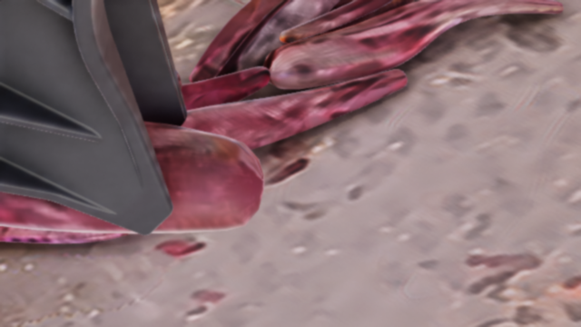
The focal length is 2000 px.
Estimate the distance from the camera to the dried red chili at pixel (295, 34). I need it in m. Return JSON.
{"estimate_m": 0.953}
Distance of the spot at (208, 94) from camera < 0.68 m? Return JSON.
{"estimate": false}
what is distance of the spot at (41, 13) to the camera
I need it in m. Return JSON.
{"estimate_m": 0.442}
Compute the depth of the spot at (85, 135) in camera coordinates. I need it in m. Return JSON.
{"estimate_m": 0.468}
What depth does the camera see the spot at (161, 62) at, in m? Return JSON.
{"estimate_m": 0.501}
